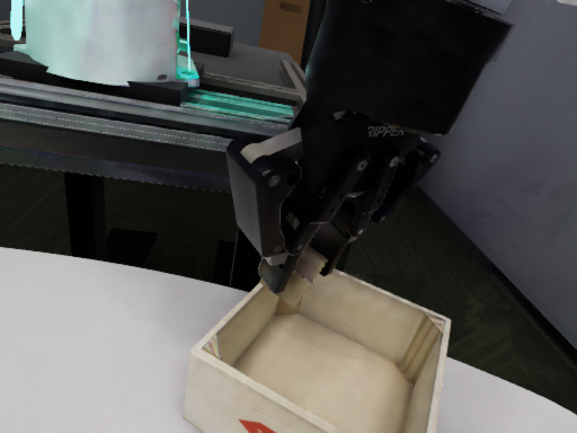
Operator: How far is the spot at column 485, row 411 from me, looking through this camera? Answer in a sentence.
Robot: The spot at column 485, row 411 appears at a camera distance of 28.6 cm.
Operator: Which is nearer to the camera, would you say: the spot at column 382, row 134 or the spot at column 76, row 191? Answer in a sentence.
Robot: In the depth comparison of the spot at column 382, row 134 and the spot at column 76, row 191, the closer one is the spot at column 382, row 134.
Operator: Straight-line distance, the spot at column 485, row 411 to the spot at column 357, row 362? Answer in a sentence.
Robot: distance from the spot at column 485, row 411 to the spot at column 357, row 362 is roughly 10.0 cm
Operator: Which is closer to the camera if you compare the spot at column 509, row 294 and the spot at column 357, row 362? Answer in a sentence.
Robot: Comparing the spot at column 509, row 294 with the spot at column 357, row 362, the nearer to the camera is the spot at column 357, row 362.
